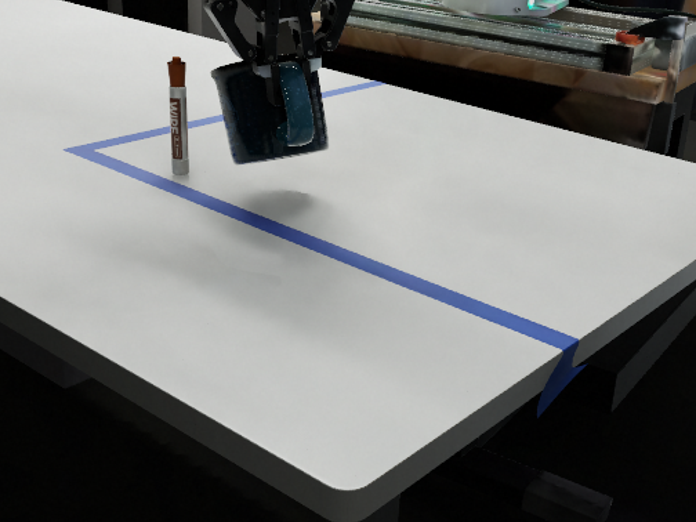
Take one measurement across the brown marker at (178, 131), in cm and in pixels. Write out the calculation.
Real span ≈ 9.2 cm
Endpoints: (177, 87), (180, 175)
Span in the image = √((180 - 177)² + (175 - 87)²) = 88 px
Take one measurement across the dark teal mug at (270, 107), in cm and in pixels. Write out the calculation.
Real span ≈ 9.7 cm
Endpoints: (222, 116), (322, 99)
Span in the image = √((322 - 222)² + (116 - 99)²) = 101 px
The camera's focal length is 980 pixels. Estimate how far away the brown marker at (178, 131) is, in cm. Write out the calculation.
Depth = focal length · real span / span in the image = 980 · 9.2 / 88 = 102.5 cm
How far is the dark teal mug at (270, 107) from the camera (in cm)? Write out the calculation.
Depth = focal length · real span / span in the image = 980 · 9.7 / 101 = 94.1 cm
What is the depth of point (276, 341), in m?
0.713
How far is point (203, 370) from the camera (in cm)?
67.0
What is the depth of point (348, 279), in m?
0.817
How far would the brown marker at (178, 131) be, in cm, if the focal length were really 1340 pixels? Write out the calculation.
Depth = focal length · real span / span in the image = 1340 · 9.2 / 88 = 140.1 cm
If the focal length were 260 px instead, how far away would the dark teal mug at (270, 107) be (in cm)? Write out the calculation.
Depth = focal length · real span / span in the image = 260 · 9.7 / 101 = 25.0 cm
